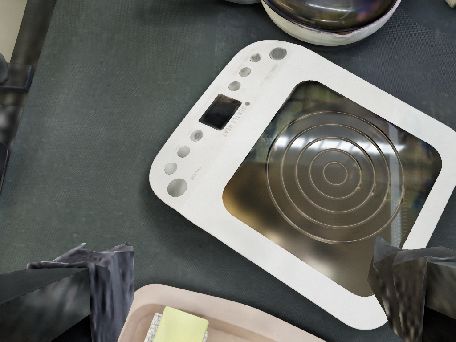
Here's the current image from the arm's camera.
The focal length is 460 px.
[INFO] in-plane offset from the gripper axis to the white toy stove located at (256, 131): 1.4 centimeters to the right, 1.5 centimeters down
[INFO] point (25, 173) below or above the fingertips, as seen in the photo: above
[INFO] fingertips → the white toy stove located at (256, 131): 19.6 centimeters
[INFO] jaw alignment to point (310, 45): 6.1 centimeters to the right, 3.6 centimeters up
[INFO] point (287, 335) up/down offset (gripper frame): 13.0 centimeters down
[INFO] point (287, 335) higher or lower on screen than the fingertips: lower
